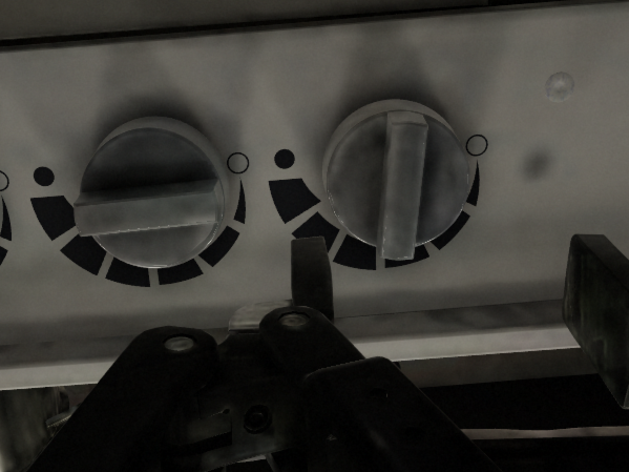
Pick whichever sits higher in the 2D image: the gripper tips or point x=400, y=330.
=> the gripper tips
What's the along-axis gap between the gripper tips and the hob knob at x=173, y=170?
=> 4 centimeters
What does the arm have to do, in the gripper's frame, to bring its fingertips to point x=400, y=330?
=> 0 centimeters to the left, then 4 centimeters down, then 5 centimeters forward
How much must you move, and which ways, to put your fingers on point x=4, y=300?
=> 12 centimeters to the left, then 4 centimeters down, then 5 centimeters forward
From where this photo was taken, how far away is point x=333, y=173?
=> 21 centimeters
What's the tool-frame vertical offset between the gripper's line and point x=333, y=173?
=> 1 centimeter up
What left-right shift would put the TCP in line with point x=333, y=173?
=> 2 centimeters to the left
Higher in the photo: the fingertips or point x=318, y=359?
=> the fingertips
